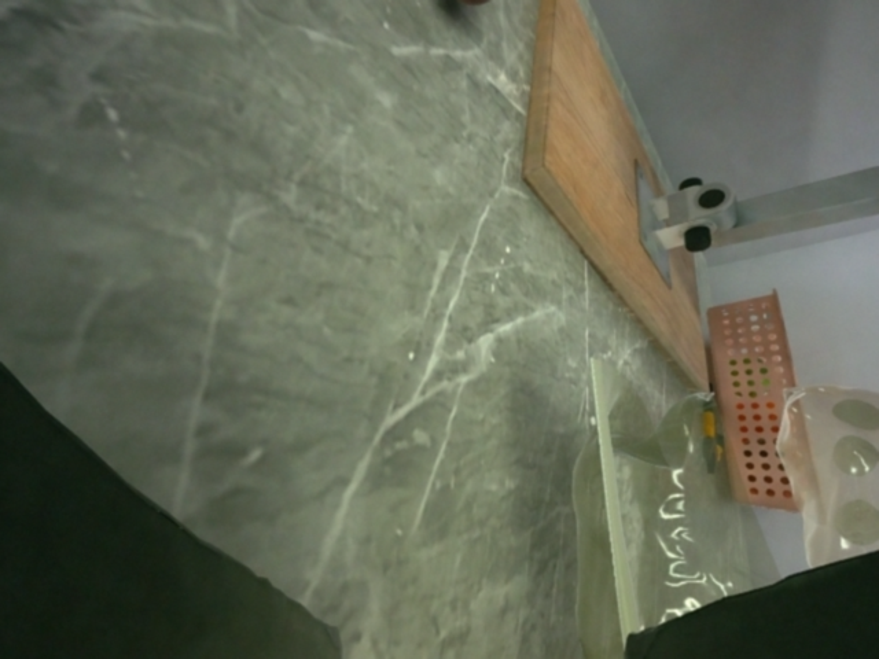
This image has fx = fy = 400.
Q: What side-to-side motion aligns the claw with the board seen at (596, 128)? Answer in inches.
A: 4.6 to the right
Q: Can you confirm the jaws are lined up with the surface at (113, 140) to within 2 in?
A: No.
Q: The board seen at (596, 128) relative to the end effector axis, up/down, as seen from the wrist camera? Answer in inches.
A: 8.3 up
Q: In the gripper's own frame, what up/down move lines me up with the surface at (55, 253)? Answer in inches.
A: 2.4 up
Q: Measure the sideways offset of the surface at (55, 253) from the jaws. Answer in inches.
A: 3.2 to the left
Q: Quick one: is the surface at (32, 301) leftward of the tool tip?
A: Yes.
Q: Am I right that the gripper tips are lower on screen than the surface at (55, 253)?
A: Yes.
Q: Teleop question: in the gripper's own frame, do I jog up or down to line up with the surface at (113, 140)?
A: up
